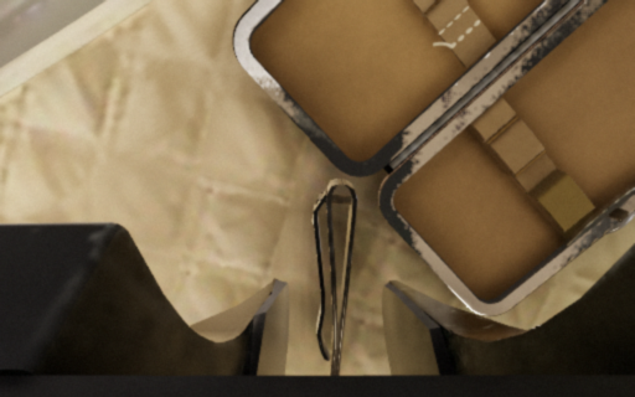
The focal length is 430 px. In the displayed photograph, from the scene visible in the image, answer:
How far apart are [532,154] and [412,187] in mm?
37

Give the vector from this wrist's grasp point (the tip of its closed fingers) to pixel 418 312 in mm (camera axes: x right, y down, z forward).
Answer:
(17, -1, -44)

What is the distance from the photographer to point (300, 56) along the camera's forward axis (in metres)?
0.129

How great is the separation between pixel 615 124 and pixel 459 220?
2.18 inches

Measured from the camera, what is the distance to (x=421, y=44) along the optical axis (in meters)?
0.128

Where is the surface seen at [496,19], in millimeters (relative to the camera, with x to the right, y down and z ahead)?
(53, -53, 126)

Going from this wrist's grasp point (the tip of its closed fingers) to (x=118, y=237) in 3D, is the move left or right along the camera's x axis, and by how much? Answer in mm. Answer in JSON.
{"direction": "left", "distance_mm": 20}

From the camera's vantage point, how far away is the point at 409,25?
127 millimetres

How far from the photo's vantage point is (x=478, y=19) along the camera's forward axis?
125mm

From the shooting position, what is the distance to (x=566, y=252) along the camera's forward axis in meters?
0.135

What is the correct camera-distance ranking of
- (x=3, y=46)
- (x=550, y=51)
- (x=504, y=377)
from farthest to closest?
(x=3, y=46) > (x=550, y=51) > (x=504, y=377)

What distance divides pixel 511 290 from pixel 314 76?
93 mm

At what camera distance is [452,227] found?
0.458 ft

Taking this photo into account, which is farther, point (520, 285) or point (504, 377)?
point (520, 285)

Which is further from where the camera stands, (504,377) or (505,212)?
(505,212)

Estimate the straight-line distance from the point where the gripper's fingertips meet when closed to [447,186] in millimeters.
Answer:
47

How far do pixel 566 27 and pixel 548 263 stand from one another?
71 millimetres

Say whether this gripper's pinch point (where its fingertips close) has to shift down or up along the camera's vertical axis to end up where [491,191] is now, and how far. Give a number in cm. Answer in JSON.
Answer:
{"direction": "up", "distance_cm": 2.8}

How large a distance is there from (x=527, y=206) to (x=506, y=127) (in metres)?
0.028

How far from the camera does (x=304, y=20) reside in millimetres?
127

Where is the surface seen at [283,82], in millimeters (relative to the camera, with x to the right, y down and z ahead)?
(-10, -35, 130)

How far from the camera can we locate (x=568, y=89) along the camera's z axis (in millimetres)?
130

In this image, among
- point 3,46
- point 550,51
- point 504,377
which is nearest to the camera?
point 504,377

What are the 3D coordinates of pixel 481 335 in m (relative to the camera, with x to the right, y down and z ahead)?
(0.027, 0.023, 0.071)

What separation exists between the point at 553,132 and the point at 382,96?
5.5 cm

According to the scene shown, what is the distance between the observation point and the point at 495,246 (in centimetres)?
14.1
